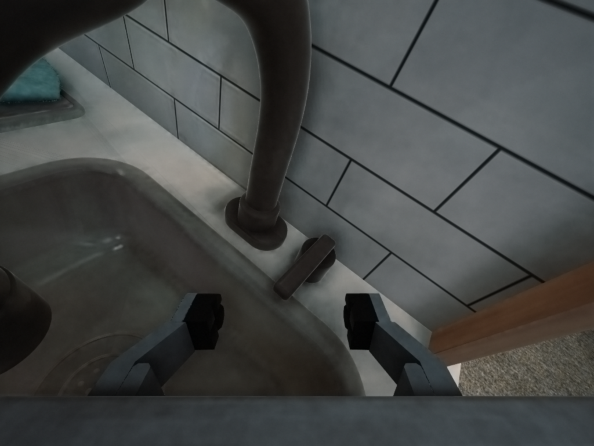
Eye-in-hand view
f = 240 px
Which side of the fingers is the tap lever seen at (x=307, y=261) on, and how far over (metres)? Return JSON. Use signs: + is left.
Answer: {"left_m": -0.012}
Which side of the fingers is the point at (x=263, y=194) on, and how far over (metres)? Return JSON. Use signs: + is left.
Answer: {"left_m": 0.013}
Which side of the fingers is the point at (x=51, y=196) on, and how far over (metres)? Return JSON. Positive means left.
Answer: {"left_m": 0.146}
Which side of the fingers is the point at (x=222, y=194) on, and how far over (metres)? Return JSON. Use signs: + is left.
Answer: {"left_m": 0.050}
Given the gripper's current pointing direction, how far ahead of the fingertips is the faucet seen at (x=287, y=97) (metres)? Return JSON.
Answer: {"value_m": 0.021}
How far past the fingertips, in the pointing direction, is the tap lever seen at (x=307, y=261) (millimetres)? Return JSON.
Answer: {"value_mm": 19}
